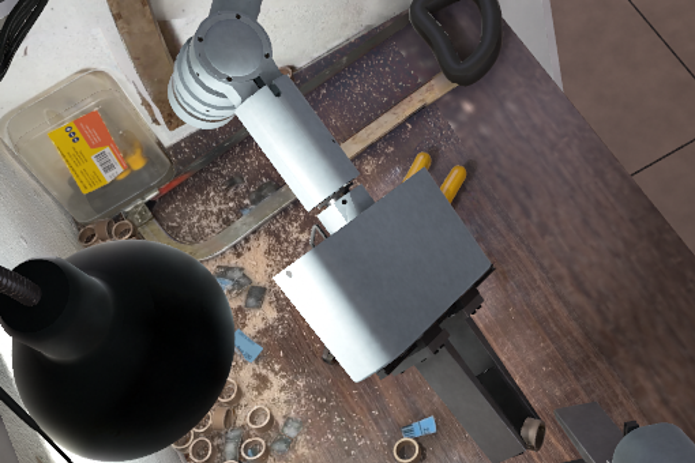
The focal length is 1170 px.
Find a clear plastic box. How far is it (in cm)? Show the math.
Position in the image: (53, 142)
Edge pixels: (39, 180), (143, 117)
Apparent span = √((143 - 39)² + (180 - 117)²) = 122 px
Actual span ≈ 10.5 cm
Distance from the camera = focal length · actual span / apparent span = 1170 · 10.5 / 122 = 100.7 cm
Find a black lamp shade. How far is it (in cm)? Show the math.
Position in the image: (153, 356)
Edge pixels: (13, 372), (234, 327)
Apparent span = √((234 - 13)² + (372 - 327)²) = 226 px
Actual span ≈ 11.9 cm
Distance from the camera = focal length · actual span / apparent span = 1170 · 11.9 / 226 = 61.6 cm
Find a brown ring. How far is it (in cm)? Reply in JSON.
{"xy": [530, 429], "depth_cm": 76.1}
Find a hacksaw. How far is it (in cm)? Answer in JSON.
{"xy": [449, 66], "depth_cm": 108.1}
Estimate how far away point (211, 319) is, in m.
0.642
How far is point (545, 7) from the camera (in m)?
1.317
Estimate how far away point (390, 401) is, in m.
0.965
